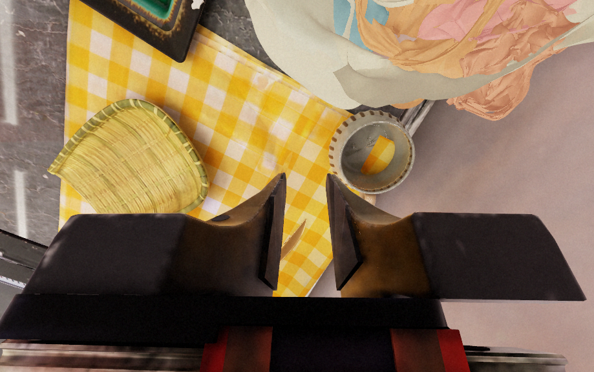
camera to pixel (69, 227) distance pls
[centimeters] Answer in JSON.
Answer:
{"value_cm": 3.7}
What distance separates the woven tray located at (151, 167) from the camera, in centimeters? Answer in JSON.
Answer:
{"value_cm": 34.3}
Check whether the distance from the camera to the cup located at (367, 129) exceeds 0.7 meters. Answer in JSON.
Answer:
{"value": false}
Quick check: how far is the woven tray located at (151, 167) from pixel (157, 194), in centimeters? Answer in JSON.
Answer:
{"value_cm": 4.4}
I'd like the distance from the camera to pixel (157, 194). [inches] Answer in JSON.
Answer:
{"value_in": 14.1}
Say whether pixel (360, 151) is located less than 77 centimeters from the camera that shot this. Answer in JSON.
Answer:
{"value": true}
